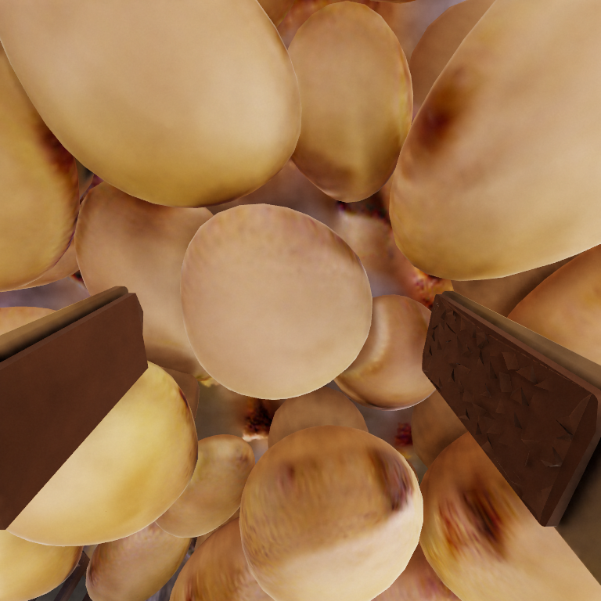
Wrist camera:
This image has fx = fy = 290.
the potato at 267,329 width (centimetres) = 6
